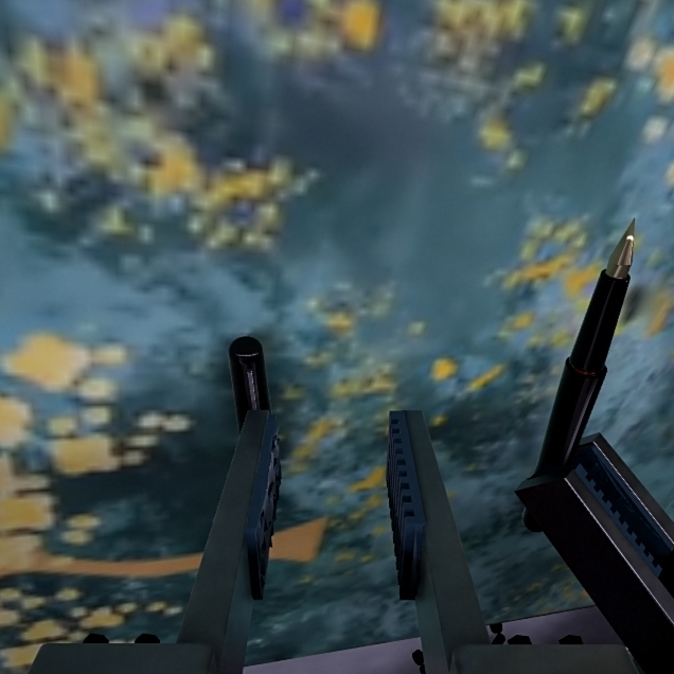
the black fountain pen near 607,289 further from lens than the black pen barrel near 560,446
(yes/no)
No.

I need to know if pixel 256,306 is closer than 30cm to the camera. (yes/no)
Yes.

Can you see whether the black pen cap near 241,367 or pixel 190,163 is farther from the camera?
The black pen cap near 241,367.

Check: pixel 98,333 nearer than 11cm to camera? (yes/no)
No.

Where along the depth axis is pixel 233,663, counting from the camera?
About 9.6cm.

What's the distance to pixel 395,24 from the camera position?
About 12.1cm.

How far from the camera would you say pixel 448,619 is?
About 9.1cm.

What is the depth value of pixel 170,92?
About 11.7cm.

